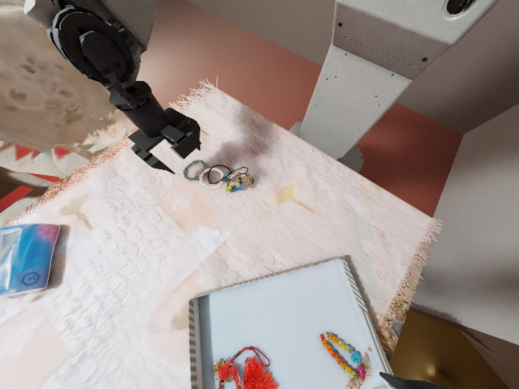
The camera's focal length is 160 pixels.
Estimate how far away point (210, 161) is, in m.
0.447
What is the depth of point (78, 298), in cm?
32.7
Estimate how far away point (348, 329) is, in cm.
31.8
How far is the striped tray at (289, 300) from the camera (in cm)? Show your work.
True span ≈ 35.3 cm
Opposite edges: (189, 322), (372, 322)
Apparent span = 372 − 189 = 183 px
Distance from the camera = focal length × true span / apparent span = 160 × 35.3 / 183 = 30.9 cm
